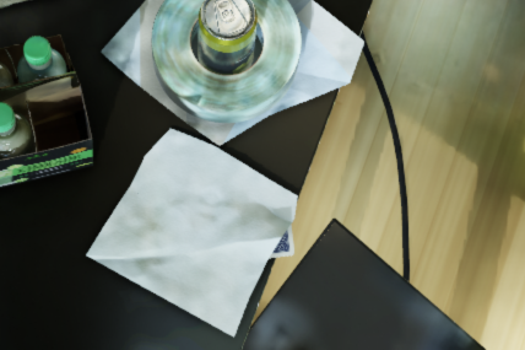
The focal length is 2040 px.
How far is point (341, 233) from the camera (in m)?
2.41
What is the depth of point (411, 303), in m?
2.40
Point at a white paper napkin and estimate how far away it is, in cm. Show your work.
Pixel: (222, 238)
Opposite edges: (128, 188), (265, 264)
Size in pixels = √((265 − 128)² + (264 − 188)²) = 157 px
True size ≈ 16.2 cm
Distance = focal length × true size / size in pixels = 2040 × 16.2 / 157 = 210.5 cm
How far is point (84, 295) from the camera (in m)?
2.06
